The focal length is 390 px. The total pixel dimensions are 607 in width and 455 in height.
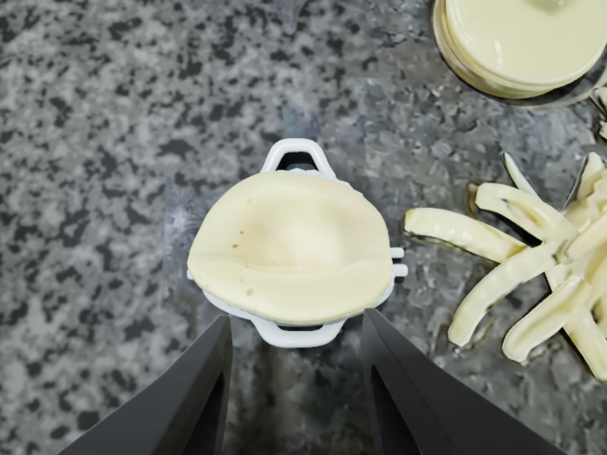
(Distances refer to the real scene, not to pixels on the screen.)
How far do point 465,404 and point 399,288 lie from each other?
0.109 meters

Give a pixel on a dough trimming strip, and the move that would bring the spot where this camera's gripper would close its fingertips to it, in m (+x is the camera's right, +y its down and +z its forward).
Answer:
(524, 207), offset (0.097, -0.038, 0.056)

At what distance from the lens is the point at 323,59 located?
0.186 meters

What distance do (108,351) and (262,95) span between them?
13.1 centimetres

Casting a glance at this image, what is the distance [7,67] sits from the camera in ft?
0.597

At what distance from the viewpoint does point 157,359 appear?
0.163 metres

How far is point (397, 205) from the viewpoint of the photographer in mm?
176

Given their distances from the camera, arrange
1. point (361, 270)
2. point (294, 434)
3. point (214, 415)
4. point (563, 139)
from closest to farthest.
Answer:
point (214, 415) < point (361, 270) < point (294, 434) < point (563, 139)

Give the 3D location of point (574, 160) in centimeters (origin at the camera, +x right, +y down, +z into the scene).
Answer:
(12.5, -3.1, 18.1)

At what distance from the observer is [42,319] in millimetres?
165

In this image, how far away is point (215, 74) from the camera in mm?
184

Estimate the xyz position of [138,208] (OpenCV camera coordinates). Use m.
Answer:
(-0.073, -0.009, 0.173)

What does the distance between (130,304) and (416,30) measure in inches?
7.21

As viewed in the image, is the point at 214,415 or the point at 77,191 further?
the point at 77,191

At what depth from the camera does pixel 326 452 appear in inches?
6.26

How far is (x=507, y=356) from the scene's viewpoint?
0.163 meters

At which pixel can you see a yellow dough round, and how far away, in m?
(340, 248), 0.165 m

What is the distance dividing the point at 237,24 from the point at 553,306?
188 mm

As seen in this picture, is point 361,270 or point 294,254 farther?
point 294,254
